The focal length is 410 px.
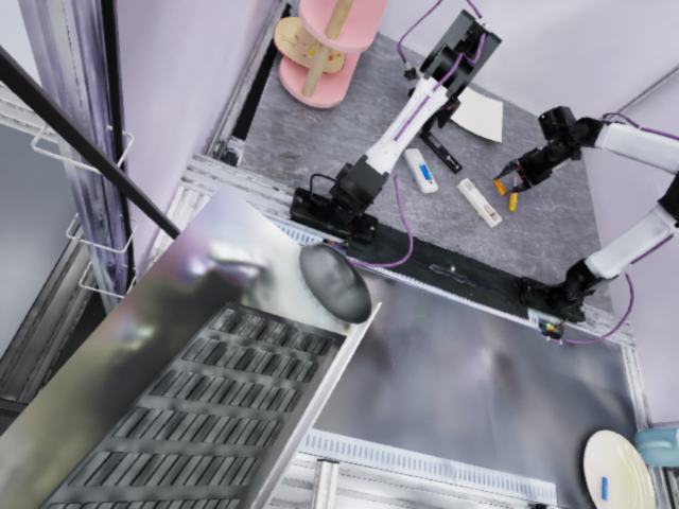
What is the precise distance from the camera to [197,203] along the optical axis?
32.05 inches

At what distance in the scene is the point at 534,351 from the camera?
3.201ft

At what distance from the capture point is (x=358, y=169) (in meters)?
0.78

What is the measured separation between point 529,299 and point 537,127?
0.73 m

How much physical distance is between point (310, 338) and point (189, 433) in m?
0.14

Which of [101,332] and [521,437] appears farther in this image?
[521,437]

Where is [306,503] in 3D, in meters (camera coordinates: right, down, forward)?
(-0.053, 0.396, 0.654)

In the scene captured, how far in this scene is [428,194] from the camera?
1.07 m

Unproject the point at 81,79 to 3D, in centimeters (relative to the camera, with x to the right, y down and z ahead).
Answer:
(-20.2, -13.7, 32.1)

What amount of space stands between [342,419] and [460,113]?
0.97 metres

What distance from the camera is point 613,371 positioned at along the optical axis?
1051 mm

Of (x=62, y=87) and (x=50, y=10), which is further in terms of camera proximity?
(x=62, y=87)

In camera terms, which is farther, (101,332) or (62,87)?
(62,87)

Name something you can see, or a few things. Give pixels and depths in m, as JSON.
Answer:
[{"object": "cream plate", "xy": [610, 461], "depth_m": 0.917}, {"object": "white remote control", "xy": [474, 194], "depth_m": 1.112}, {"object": "black remote control", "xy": [441, 153], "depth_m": 1.140}, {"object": "pink tiered shelf", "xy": [321, 22], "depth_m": 0.881}]

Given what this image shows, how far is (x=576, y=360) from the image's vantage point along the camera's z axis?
1018 millimetres

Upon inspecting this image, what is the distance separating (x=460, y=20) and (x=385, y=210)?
0.42 metres

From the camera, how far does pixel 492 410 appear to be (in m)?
0.86

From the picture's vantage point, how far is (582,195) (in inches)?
53.43
